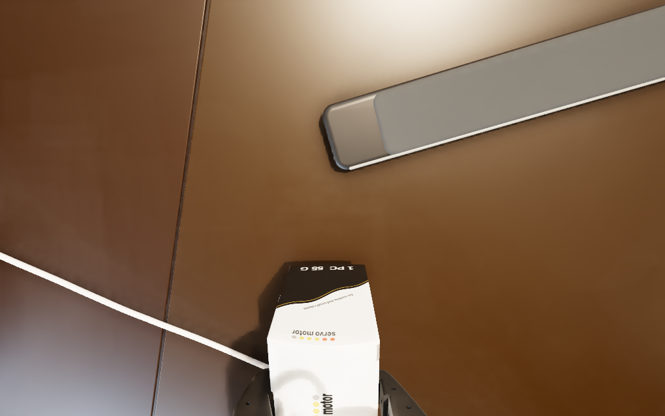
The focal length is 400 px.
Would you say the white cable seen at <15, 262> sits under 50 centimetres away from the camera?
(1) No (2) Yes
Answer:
(2) Yes
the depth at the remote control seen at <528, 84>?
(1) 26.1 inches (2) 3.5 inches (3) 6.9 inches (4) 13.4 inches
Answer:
(3) 6.9 inches
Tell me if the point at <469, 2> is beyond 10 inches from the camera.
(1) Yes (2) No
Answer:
(2) No
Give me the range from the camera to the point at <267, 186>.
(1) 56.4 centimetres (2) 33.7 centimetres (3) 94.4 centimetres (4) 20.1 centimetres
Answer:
(4) 20.1 centimetres
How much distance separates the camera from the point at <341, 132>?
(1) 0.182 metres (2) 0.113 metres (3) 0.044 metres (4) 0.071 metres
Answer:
(1) 0.182 metres
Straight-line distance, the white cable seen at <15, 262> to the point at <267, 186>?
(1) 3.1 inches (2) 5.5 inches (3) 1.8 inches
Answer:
(2) 5.5 inches
